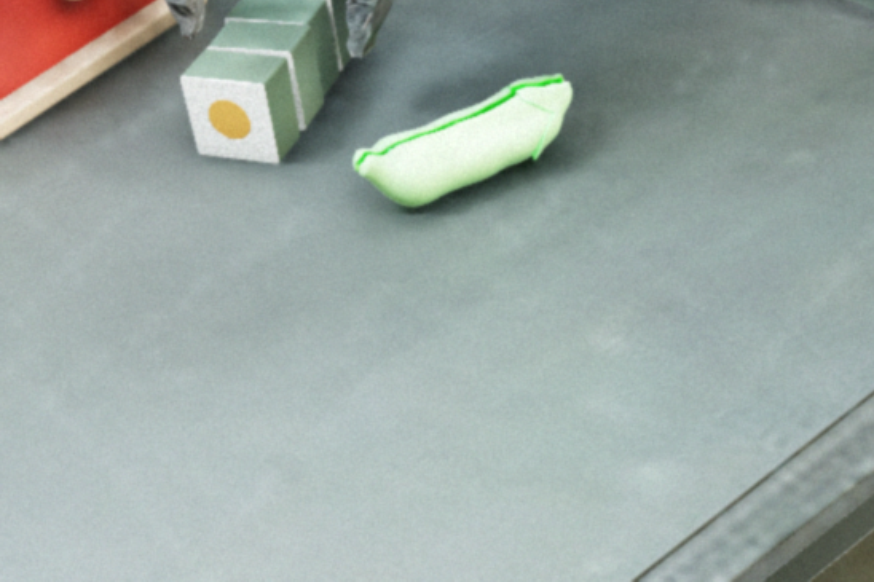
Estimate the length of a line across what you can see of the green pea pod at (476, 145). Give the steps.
True size: about 8.2 cm
Endpoints: (378, 188), (569, 106)
Size in pixels = sqrt((569 - 378)^2 + (188 - 106)^2) = 208 px
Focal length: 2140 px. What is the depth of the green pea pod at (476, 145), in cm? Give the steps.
Depth = focal length * true size / size in pixels = 2140 * 8.2 / 208 = 84.4 cm
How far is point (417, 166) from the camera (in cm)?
80.0
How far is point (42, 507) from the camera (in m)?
0.701
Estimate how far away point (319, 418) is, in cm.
72.1
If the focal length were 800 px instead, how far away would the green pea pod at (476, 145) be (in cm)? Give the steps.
Depth = focal length * true size / size in pixels = 800 * 8.2 / 208 = 31.5 cm
